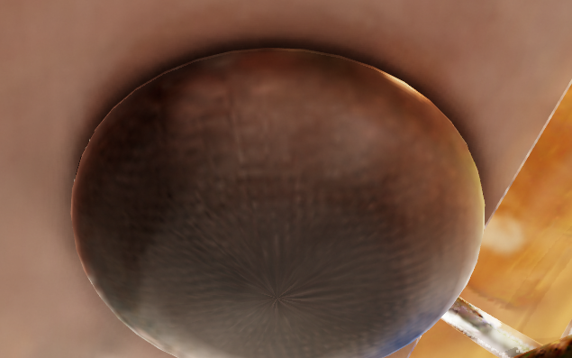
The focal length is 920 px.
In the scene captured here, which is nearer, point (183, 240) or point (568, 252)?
point (183, 240)

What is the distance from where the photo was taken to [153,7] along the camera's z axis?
107 mm

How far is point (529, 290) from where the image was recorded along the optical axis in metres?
1.181

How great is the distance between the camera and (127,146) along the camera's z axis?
108 millimetres

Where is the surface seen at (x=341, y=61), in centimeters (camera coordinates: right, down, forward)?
(0.7, -1.4, 10.7)

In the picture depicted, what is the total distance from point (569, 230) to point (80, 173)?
1068 millimetres

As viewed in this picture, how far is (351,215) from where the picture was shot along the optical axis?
10.7 centimetres

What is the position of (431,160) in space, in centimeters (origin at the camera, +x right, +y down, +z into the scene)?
(1.7, -0.2, 10.9)

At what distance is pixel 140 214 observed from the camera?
0.360ft

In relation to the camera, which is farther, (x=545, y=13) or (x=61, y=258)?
(x=61, y=258)

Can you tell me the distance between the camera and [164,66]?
112 mm

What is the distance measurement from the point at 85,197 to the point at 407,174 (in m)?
0.040

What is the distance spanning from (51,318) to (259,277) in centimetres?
4.5

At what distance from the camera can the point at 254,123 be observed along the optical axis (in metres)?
0.104

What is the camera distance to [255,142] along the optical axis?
0.104m

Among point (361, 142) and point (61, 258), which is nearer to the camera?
point (361, 142)
